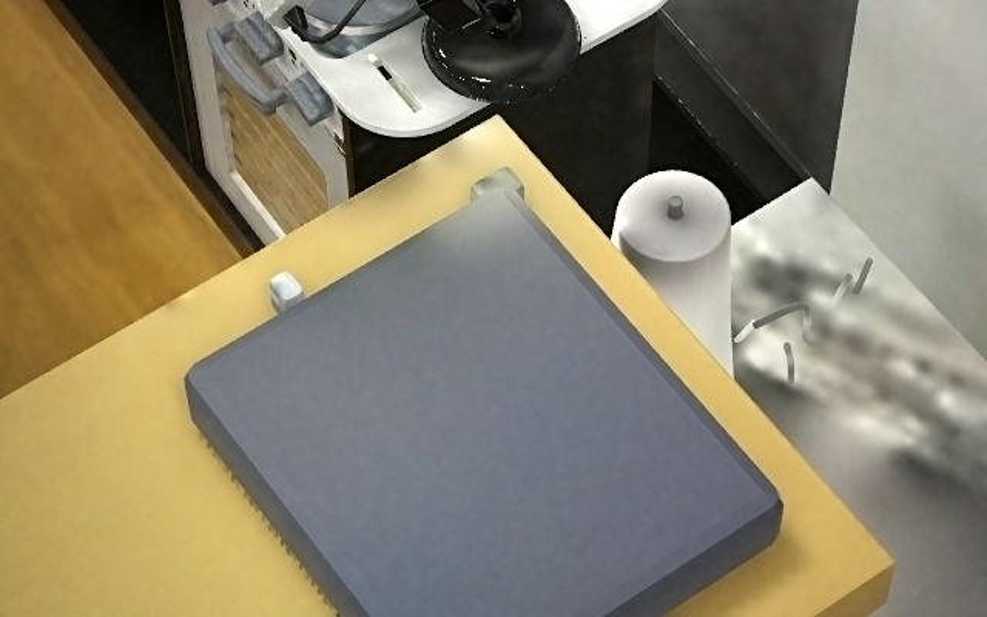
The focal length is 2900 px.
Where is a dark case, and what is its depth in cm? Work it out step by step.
Location: (603, 498)
Edges: (314, 582), (641, 333)
Apparent span = √((641 − 314)² + (582 − 333)²) = 411 px
Physical span ≈ 20.0 cm
Depth = focal length × physical span ÷ apparent span = 2900 × 20.0 ÷ 411 = 141.1 cm
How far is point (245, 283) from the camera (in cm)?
147.5
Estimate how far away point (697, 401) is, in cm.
138.2
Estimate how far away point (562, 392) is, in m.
1.383
